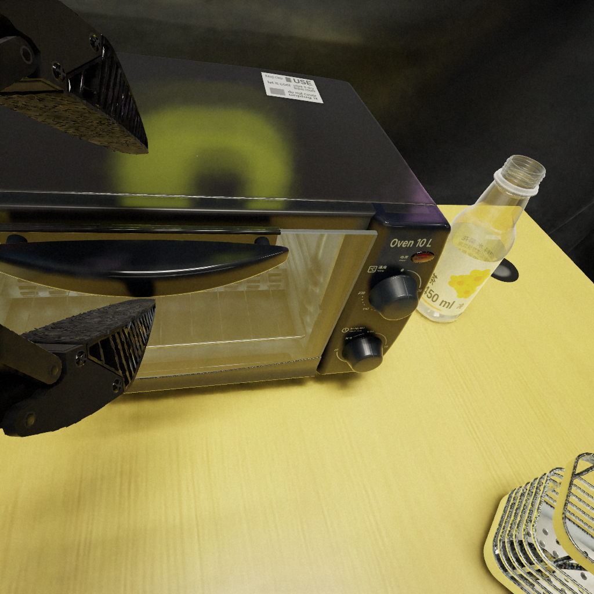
Q: Looking at this frame, how far are the fingertips from the clear container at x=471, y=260?
A: Distance from the claw tips to the clear container is estimated at 32.5cm.
Q: Say the move that gets the fingers lined up with the silver wire utensil basket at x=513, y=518.
A: Pointing the fingers straight at the silver wire utensil basket calls for a shift of 22.7cm right and 21.2cm down.
Q: left/right + up/down from the tool axis to the spot at x=111, y=540
A: The planar move that aligns the end effector with the spot at x=111, y=540 is 6.2cm left and 21.5cm down.
Q: Left of the end effector or right of it, where's the spot at x=340, y=380?
A: Relative to my fingers, the spot at x=340, y=380 is on my right.
Q: Report the horizontal and vertical correction that brings the gripper in line with the spot at x=263, y=201.
A: The sideways and vertical offset from the gripper's axis to the spot at x=263, y=201 is 4.8cm right and 1.7cm up.
Q: Estimate the distance from the camera to the silver wire utensil basket.
A: Seen from the camera, the silver wire utensil basket lies at a depth of 29.8cm.
